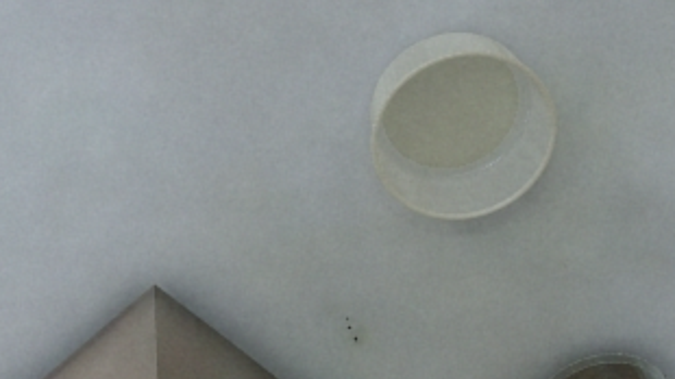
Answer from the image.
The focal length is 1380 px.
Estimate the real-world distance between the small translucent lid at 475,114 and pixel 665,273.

Straight line: 0.076 m.

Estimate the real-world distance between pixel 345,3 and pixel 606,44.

Straight line: 0.067 m.

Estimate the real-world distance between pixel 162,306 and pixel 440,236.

Straight line: 0.077 m.

